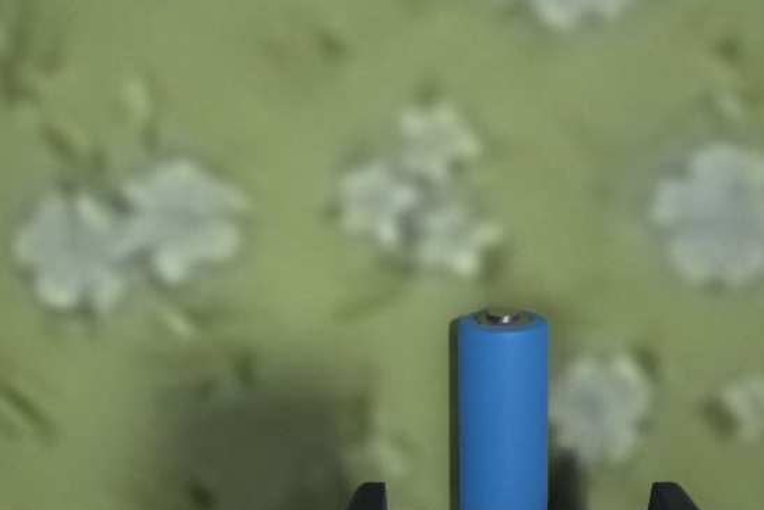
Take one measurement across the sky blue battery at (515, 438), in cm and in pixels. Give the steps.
True span ≈ 1.3 cm
Edges: (459, 438), (547, 438)
Apparent span = 547 − 459 = 88 px
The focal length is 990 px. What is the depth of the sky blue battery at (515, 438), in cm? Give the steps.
Depth = focal length × true span / apparent span = 990 × 1.3 / 88 = 14.6 cm
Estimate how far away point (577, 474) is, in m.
0.164
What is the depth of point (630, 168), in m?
0.155
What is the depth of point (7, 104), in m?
0.152
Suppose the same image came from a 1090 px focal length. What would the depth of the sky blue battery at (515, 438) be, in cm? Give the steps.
Depth = focal length × true span / apparent span = 1090 × 1.3 / 88 = 16.1 cm
